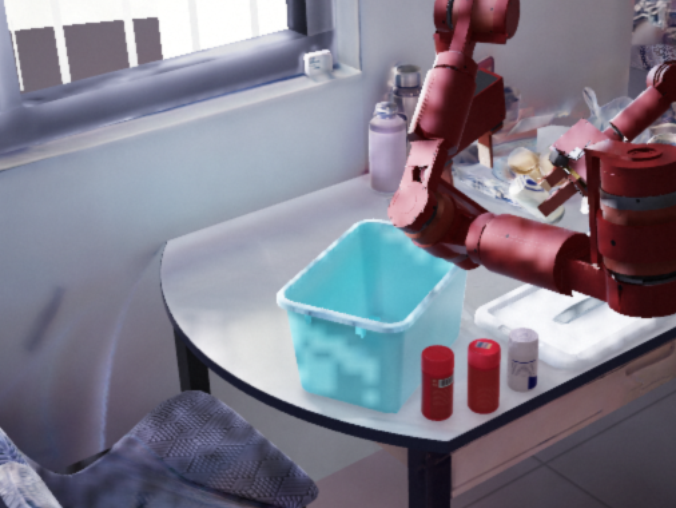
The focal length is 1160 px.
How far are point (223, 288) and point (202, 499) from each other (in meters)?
0.374

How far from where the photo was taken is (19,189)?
6.706 feet

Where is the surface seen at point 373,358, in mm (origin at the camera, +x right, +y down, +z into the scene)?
(51, 152, 1679)

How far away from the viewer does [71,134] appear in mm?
2154

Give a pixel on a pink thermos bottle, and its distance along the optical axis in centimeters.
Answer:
(392,147), 237.5 centimeters

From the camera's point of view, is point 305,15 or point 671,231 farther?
point 305,15

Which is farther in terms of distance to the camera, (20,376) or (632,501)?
(632,501)

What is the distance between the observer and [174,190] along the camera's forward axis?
224.0 cm

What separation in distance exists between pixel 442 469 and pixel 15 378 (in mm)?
892

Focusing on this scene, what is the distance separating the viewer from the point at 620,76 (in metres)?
2.921

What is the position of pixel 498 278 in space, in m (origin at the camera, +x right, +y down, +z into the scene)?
(0.289, 0.044, 2.084)

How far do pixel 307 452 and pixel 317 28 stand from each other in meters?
0.986

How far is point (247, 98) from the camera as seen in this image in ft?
7.524

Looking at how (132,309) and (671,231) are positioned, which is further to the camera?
(132,309)

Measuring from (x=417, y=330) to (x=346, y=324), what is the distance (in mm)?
117

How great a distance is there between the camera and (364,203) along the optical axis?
7.831 feet

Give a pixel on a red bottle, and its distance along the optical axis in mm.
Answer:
(484, 401), 1705 mm

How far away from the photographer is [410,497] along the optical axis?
176.3cm

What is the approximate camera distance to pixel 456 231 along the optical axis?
145.2 centimetres
